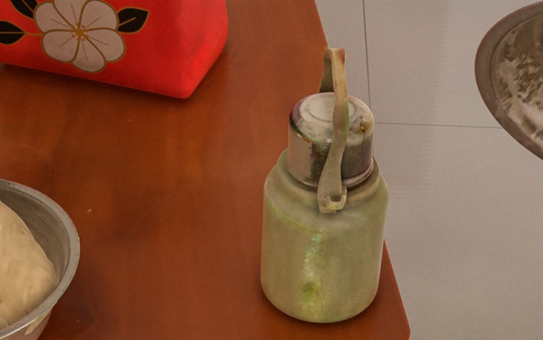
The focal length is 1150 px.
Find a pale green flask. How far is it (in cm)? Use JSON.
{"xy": [326, 263], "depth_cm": 94.0}
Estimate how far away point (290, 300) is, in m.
0.975
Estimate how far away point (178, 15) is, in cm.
118.2
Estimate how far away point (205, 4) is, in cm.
124.2
